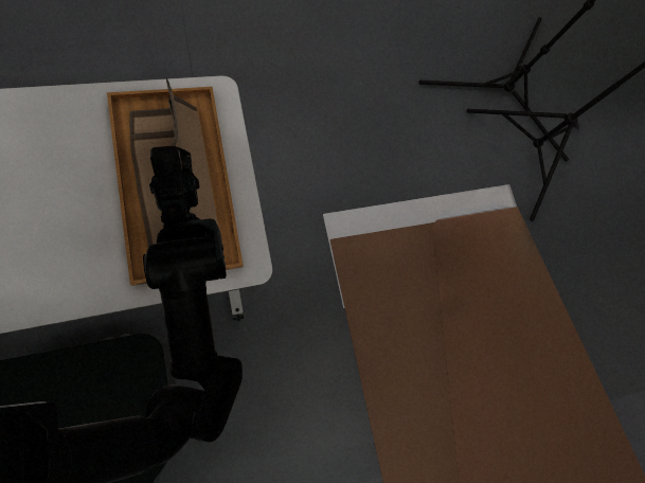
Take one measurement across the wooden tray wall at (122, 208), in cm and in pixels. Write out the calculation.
True size ≈ 49.2 cm
Edges: (109, 94), (132, 283)
Size in pixels = √((132 - 109)² + (283 - 94)²) = 190 px
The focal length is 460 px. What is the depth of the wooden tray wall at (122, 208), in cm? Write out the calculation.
Depth = focal length · true size / size in pixels = 460 · 49.2 / 190 = 119.1 cm
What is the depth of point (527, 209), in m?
2.354
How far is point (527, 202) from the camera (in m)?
2.364
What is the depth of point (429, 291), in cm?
210.6
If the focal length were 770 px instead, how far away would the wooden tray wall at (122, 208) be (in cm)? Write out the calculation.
Depth = focal length · true size / size in pixels = 770 · 49.2 / 190 = 199.4 cm
